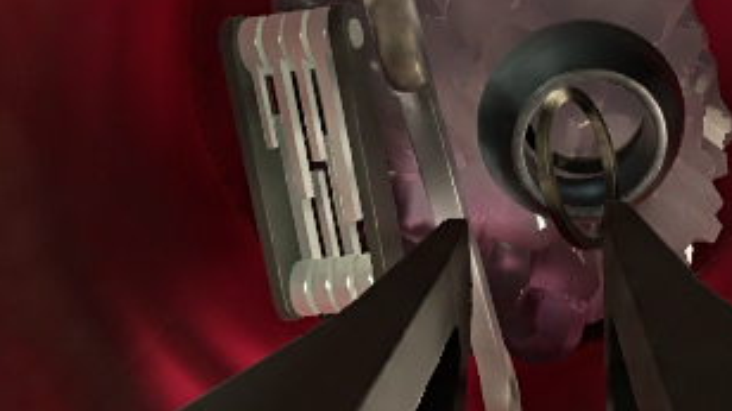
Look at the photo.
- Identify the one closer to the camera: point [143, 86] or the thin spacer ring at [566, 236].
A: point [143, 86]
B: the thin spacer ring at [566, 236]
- B: the thin spacer ring at [566, 236]
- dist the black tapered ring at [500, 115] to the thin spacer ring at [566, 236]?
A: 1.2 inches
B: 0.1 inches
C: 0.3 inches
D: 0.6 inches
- A: 1.2 inches
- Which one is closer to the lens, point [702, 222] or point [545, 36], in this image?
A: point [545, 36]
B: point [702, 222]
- A: point [545, 36]
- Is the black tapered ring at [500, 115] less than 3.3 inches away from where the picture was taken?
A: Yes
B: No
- B: No
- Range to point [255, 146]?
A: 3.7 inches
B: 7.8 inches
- B: 7.8 inches
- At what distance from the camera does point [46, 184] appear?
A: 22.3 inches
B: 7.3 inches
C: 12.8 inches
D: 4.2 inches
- B: 7.3 inches
